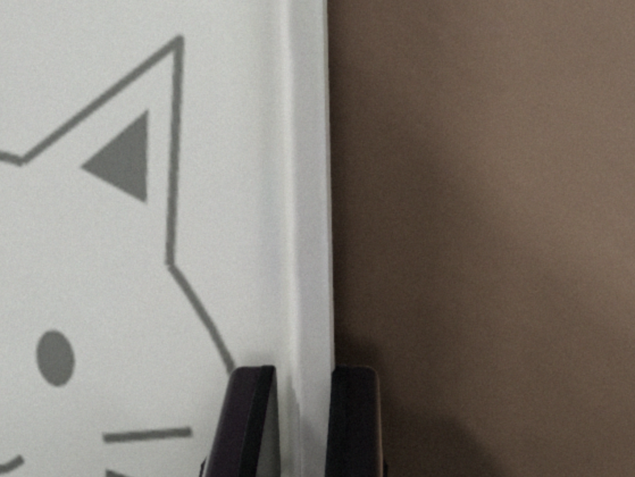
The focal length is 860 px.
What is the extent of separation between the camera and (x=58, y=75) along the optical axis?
14.0cm

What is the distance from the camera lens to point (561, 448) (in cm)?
13.6

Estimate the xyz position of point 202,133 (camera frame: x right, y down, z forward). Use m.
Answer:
(-0.017, -0.016, 0.131)

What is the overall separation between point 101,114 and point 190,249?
0.03 metres

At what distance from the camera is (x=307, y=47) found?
11.3 centimetres

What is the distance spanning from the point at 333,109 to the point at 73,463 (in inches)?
2.92

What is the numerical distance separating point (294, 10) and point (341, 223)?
0.04 m

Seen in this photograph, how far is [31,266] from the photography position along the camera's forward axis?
14.6 cm

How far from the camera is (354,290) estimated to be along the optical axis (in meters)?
0.15

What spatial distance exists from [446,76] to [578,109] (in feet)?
0.07

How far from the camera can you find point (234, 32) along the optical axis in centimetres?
12.8

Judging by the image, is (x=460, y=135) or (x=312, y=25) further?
(x=460, y=135)

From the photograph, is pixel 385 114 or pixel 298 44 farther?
pixel 385 114

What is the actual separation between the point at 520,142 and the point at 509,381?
0.125 feet

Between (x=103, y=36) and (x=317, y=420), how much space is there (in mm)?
67

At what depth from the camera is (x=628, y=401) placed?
0.13 metres

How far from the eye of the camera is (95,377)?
5.65 inches

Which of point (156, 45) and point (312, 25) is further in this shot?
point (156, 45)

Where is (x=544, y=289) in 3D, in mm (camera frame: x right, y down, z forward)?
(36, 8, 134)

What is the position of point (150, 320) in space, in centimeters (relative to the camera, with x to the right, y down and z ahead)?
(-2.7, 1.3, 13.9)

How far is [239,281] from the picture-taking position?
0.13 m
